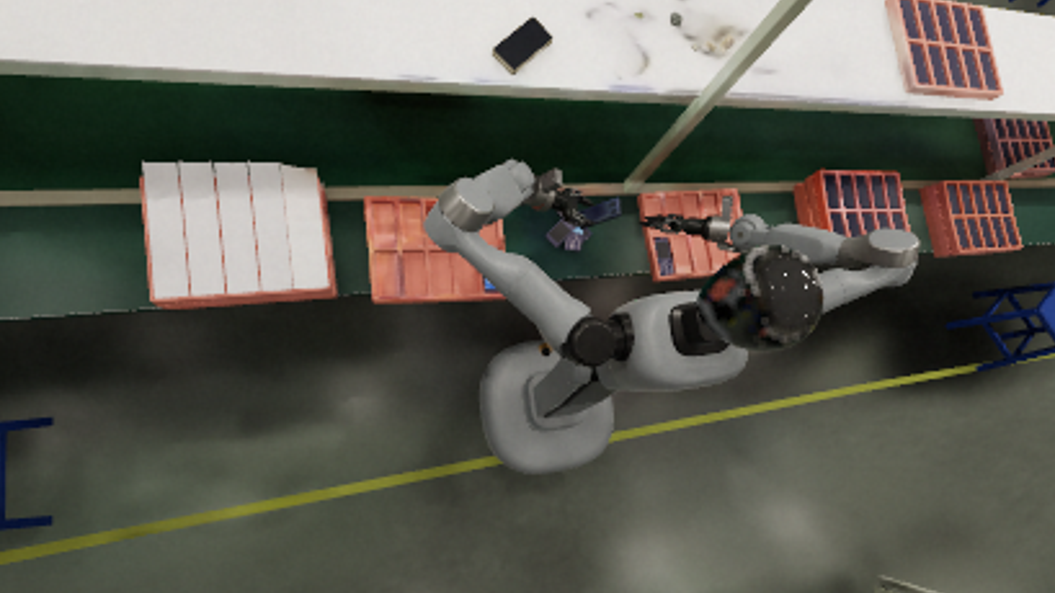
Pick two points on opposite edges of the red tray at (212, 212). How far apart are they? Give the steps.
Actual span ≈ 34.8 cm
Edges: (231, 162), (240, 298)
Span in the image = √((240 − 231)² + (298 − 162)²) = 136 px
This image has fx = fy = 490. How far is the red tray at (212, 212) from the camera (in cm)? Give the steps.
Depth = focal length × actual span ÷ span in the image = 490 × 34.8 ÷ 136 = 125.4 cm
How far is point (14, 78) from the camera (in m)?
1.238
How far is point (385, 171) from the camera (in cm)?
147.7
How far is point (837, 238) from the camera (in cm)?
119.9
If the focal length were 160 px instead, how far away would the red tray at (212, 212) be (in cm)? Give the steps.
Depth = focal length × actual span ÷ span in the image = 160 × 34.8 ÷ 136 = 40.9 cm
